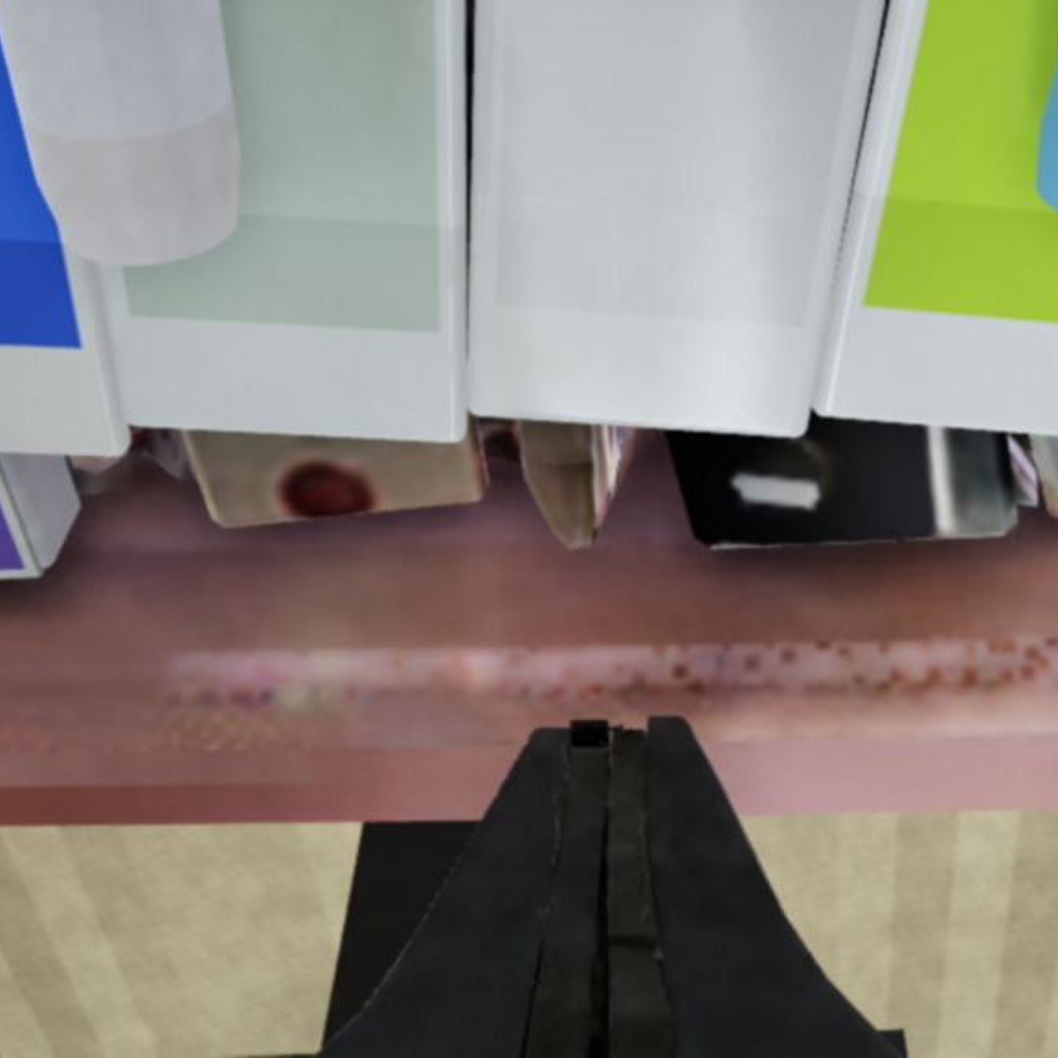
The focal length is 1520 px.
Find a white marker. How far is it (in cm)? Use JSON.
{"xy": [131, 136], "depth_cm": 8.8}
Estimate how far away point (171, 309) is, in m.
0.109
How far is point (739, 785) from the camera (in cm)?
12.9
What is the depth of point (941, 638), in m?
0.128
